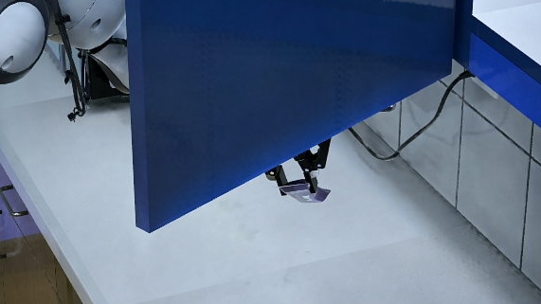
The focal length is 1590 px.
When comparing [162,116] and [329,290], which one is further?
[329,290]

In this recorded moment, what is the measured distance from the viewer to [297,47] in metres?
1.521

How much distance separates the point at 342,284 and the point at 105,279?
0.361 m

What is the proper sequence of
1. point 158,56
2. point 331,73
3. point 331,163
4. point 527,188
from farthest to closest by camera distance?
point 331,163 → point 527,188 → point 331,73 → point 158,56

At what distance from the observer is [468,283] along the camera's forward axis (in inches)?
94.94

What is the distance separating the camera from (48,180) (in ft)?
8.827

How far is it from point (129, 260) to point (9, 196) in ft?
1.839

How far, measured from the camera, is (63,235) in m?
2.535

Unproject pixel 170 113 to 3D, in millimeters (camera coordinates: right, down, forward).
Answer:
(-90, -35, 1415)

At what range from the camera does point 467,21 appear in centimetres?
171.7

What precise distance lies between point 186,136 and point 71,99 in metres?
1.545

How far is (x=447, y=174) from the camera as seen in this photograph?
260.3cm

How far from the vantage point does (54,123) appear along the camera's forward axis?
2873 mm

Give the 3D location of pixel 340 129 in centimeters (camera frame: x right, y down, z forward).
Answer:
(7.1, -2.3, 161.8)

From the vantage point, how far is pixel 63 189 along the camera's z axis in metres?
2.662

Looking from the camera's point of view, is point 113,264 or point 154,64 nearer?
point 154,64

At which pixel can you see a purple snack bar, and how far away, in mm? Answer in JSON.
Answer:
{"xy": [303, 194], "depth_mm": 2095}

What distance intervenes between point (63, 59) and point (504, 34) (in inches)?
58.13
